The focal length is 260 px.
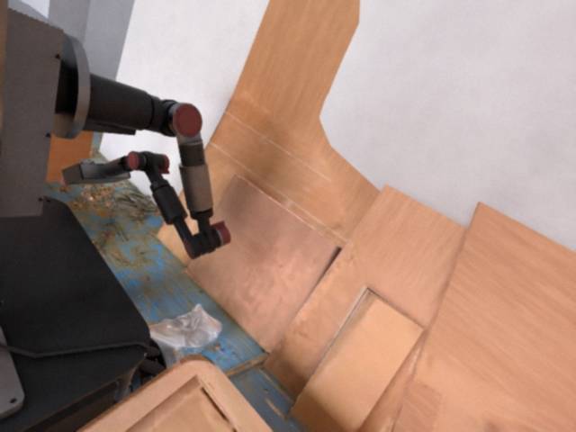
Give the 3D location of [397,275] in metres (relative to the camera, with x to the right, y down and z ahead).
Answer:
(0.331, 0.181, 0.785)

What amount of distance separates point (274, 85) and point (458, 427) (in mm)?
1258

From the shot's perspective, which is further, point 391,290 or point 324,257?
point 324,257

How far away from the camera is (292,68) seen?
3.296 ft

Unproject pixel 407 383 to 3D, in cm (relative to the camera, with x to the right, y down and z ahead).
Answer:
(34.8, 48.9, 75.7)

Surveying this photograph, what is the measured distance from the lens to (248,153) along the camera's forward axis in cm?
109.7

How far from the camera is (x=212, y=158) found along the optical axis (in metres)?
1.165

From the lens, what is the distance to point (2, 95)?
0.252 meters

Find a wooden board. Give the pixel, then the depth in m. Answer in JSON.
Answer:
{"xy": [319, 404], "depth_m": 0.793}

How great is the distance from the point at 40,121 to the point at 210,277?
0.817m

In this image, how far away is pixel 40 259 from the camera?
0.551 m

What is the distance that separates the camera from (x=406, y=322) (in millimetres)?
747

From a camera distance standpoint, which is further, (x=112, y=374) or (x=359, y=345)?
(x=359, y=345)

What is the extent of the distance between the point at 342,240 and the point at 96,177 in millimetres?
784

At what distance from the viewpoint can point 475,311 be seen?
0.686 metres

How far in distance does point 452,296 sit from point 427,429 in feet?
1.245

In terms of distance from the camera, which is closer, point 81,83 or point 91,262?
point 81,83

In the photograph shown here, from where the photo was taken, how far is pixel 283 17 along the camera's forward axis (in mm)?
1001
